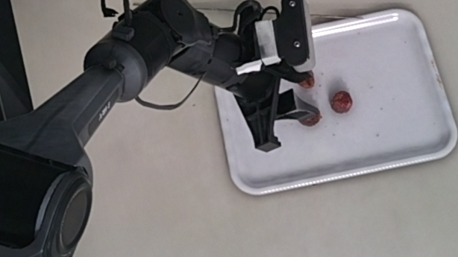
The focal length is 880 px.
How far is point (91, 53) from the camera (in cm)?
74.2
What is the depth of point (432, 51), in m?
1.057
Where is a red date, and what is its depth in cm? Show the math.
Position in the image: (336, 103)
Edge pixels: (333, 110), (349, 94)
Size in the image = sqrt((349 - 333)^2 + (110 - 94)^2) = 23 px
True size: about 2.7 cm
Distance from the camera = focal length * true size / size in the image = 880 * 2.7 / 23 = 103.3 cm
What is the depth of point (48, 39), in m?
1.143
